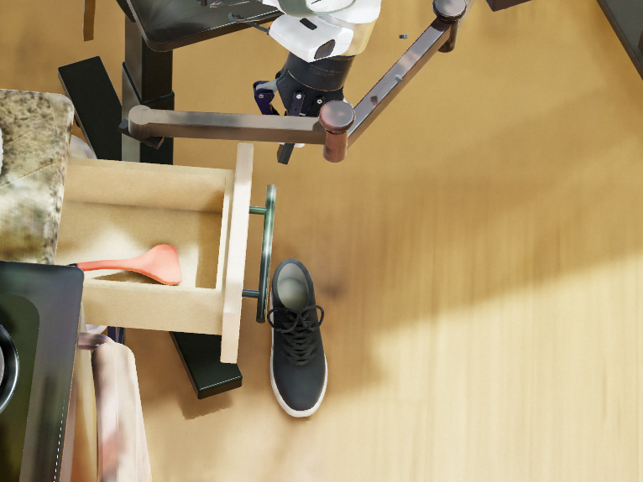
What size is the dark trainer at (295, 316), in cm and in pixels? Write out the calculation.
Real size ≈ 24.3 cm
Opposite edges: (292, 258), (301, 416)
Apparent size = √((301 − 292)² + (416 − 258)²) = 158 px
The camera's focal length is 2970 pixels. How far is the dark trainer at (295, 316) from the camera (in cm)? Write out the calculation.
Depth = focal length × real size ÷ apparent size = 2970 × 24.3 ÷ 158 = 456.8 cm
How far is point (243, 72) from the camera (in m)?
4.636
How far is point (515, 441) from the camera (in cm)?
427.0
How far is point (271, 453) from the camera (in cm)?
424.8
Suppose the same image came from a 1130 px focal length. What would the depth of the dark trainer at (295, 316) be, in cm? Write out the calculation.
Depth = focal length × real size ÷ apparent size = 1130 × 24.3 ÷ 158 = 173.8 cm
